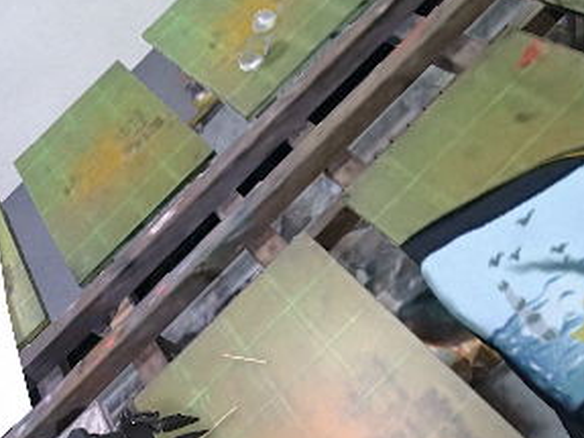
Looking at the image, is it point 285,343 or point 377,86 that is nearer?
point 285,343

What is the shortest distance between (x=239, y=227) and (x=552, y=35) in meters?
1.30

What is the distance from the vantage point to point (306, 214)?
2.36m

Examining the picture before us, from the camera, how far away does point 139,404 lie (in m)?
1.03

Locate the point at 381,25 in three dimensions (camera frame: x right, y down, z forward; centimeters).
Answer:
(17.0, -36.8, 121.1)

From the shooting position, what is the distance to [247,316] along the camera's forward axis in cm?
102.9

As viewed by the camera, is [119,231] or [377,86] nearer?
[377,86]

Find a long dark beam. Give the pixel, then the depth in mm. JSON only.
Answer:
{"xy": [332, 135], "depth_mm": 1099}

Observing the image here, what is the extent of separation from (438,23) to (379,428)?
2.275ft

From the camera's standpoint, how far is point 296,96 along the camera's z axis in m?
1.19

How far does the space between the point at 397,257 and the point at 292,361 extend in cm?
68.4

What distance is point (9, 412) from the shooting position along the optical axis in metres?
1.11

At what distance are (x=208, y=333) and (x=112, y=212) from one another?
1.437 feet

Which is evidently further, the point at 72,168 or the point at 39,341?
the point at 72,168

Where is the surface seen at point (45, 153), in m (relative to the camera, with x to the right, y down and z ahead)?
(-0.640, -0.169, 1.624)

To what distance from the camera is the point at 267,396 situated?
36.61 inches

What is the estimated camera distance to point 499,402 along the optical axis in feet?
5.47

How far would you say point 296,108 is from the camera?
1201 mm
